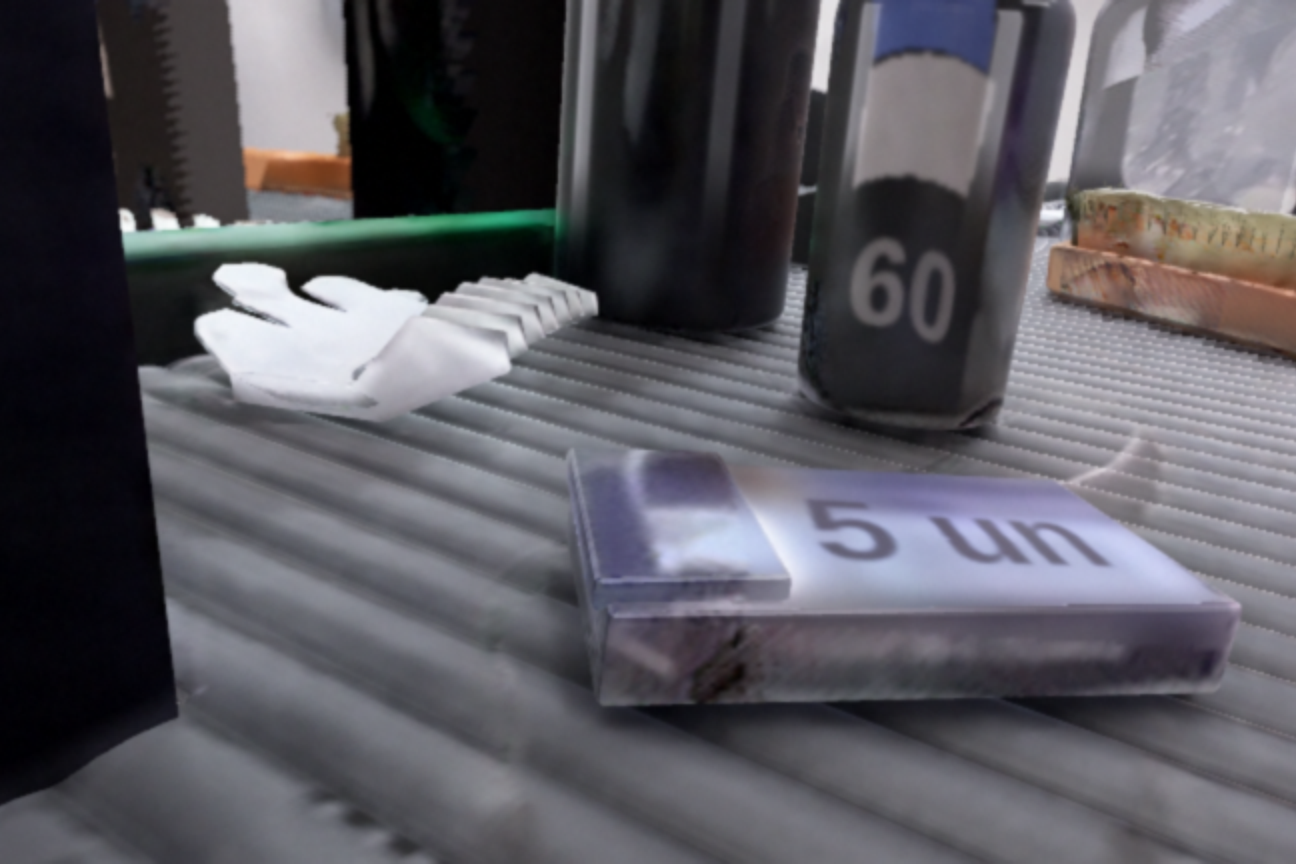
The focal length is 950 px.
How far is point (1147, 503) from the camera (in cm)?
13.4
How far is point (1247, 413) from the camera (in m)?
0.187
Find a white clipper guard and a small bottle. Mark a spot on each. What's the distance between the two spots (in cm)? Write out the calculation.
White clipper guard: at (371, 369), depth ≈ 12.9 cm
Small bottle: at (951, 137), depth ≈ 13.5 cm
Gap across the image ≈ 8.7 cm
Depth gap = 13.5 − 12.9 = 0.6 cm
Total distance = √(gap across the image² + depth gap²) = √(8.7² + 0.6²) = 8.7 cm
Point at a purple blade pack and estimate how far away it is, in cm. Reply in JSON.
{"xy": [815, 603], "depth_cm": 7.7}
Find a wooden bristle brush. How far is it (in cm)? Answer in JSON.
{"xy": [1219, 269], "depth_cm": 25.6}
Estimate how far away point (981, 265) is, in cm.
14.2
